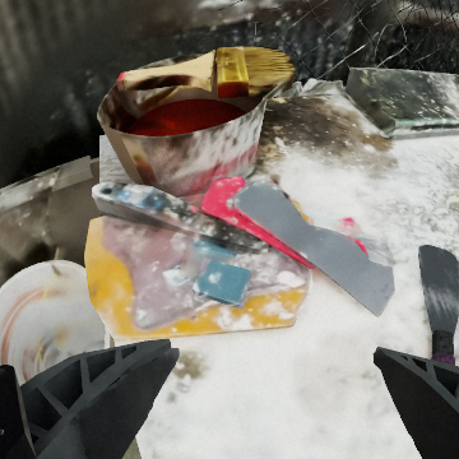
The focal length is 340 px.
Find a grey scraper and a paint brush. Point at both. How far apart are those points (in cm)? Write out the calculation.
Grey scraper: pixel (321, 247), depth ≈ 27.8 cm
Paint brush: pixel (263, 70), depth ≈ 28.8 cm
Offset in the image plane ≈ 18.3 cm
Depth offset = 28.8 - 27.8 = 1.0 cm
Distance = √(offset in the image plane² + depth offset²) = √(18.3² + 1.0²) = 18.3 cm
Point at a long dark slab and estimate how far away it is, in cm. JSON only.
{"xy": [412, 102], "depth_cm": 41.6}
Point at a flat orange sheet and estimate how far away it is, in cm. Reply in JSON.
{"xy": [147, 265], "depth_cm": 26.2}
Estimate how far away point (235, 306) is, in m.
0.249
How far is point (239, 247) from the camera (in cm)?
27.8
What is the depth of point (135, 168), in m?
0.285
